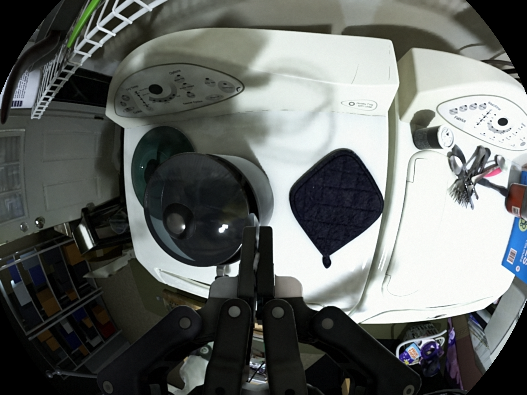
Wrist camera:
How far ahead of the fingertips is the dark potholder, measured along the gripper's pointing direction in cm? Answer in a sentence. Along where the gripper points, the separation between its tips and the dark potholder is 18.1 centimeters.
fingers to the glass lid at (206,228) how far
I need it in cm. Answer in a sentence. The gap between the jaw tips and the glass lid at (206,228) is about 19.0 centimeters.
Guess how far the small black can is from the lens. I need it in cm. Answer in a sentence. The camera depth at the small black can is 21.0 centimeters.
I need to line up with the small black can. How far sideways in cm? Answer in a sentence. The lateral move that lines the hand up with the small black can is 28.8 centimeters to the right.
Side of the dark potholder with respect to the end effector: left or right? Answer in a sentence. The dark potholder is positioned to the gripper's right.
